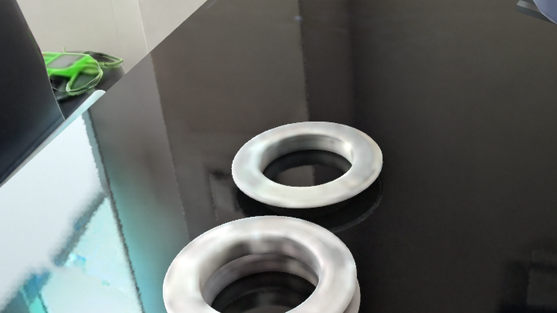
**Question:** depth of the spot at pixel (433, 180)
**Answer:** 31.8 centimeters.

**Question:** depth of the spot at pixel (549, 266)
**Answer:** 26.7 centimeters.

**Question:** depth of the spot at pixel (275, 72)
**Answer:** 41.9 centimeters.

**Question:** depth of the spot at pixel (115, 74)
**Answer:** 118.1 centimeters.

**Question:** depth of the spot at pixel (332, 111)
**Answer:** 37.6 centimeters.

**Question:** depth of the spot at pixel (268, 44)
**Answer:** 45.2 centimeters.

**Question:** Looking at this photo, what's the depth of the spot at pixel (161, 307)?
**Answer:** 26.8 centimeters.

